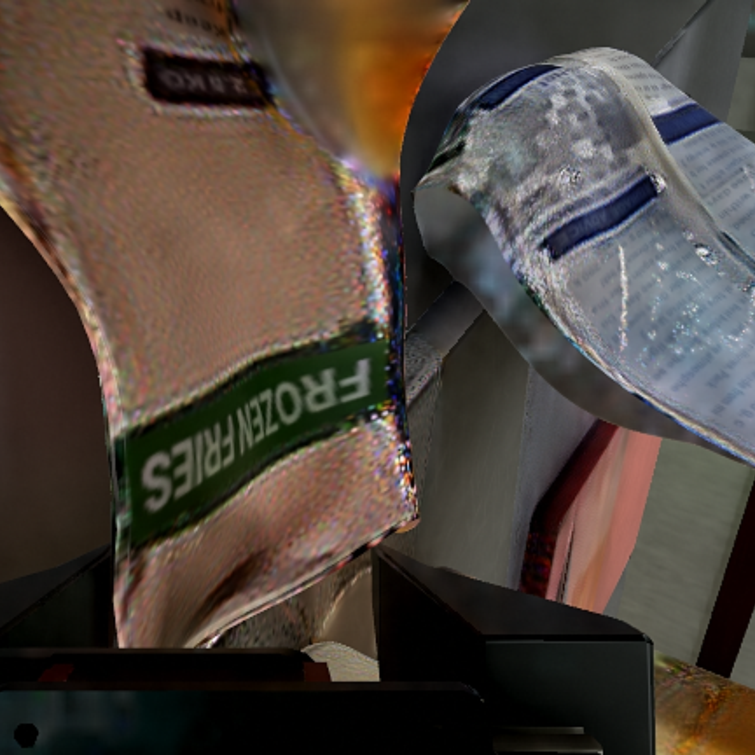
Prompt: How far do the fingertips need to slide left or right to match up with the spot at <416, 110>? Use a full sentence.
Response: Lining my fingers up with the spot at <416, 110> takes a sideways move of 0.056 meters right.

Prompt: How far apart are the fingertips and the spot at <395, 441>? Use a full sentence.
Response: The spot at <395, 441> is located 0.085 meters from the end effector's fingertips.

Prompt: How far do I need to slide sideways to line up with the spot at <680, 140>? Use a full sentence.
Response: Laterally, the spot at <680, 140> lies away from the gripper tips by 0.162 meters right.

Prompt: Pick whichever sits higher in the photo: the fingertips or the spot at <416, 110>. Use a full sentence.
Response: The spot at <416, 110> is higher in the photo.

